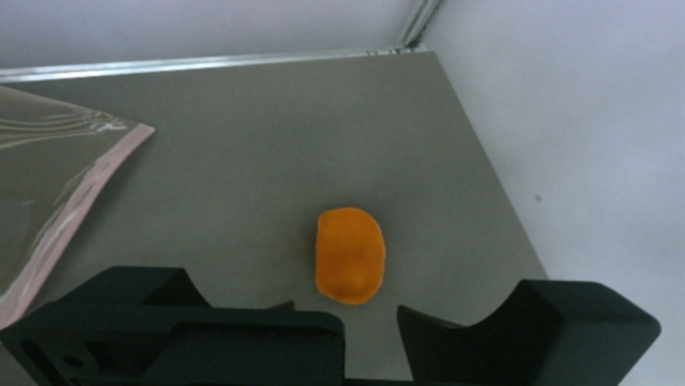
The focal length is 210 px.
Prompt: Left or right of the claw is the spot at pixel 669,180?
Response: right

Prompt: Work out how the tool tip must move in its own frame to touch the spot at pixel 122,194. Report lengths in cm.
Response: 21.4 centimeters to the left, 5.6 centimeters up, 7.1 centimeters forward

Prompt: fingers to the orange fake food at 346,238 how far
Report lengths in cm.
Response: 5.0 centimeters

